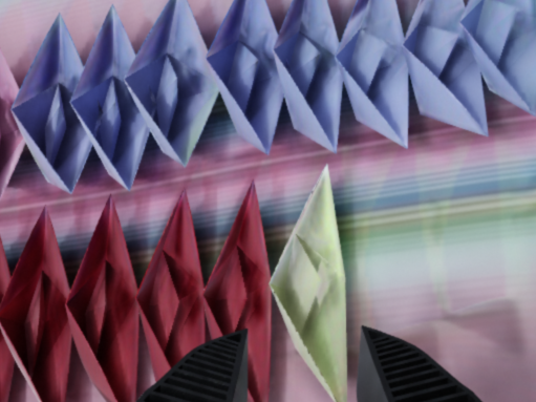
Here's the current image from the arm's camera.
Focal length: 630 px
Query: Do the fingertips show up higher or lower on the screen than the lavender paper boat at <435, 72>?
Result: Lower
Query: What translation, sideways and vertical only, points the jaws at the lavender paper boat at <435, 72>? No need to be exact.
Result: Right 5 cm, up 8 cm
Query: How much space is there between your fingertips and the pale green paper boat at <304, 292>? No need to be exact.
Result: 5 cm
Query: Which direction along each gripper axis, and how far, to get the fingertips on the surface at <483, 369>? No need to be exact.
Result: Right 7 cm, down 2 cm, forward 3 cm
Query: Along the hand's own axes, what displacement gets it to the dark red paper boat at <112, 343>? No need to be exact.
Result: Left 8 cm, down 3 cm, forward 6 cm
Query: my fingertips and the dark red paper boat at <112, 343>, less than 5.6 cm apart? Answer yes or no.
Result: No
